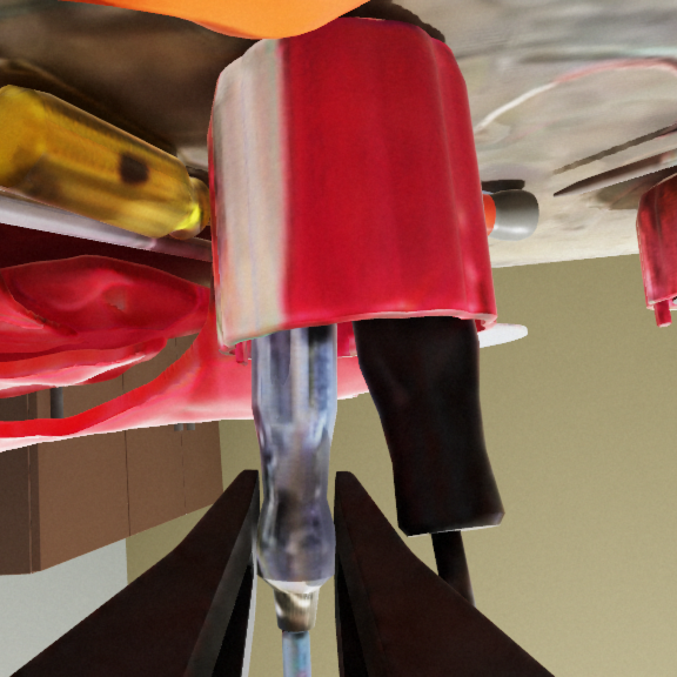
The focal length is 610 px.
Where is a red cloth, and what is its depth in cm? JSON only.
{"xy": [0, 340], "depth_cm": 17.0}
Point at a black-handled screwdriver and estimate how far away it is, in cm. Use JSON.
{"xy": [434, 356], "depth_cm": 9.4}
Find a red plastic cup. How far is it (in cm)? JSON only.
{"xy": [299, 202], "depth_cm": 9.2}
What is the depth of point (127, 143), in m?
0.121
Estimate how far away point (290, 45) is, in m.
0.096
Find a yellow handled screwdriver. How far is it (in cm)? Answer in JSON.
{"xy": [44, 134], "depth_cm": 10.1}
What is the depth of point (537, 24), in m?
0.106
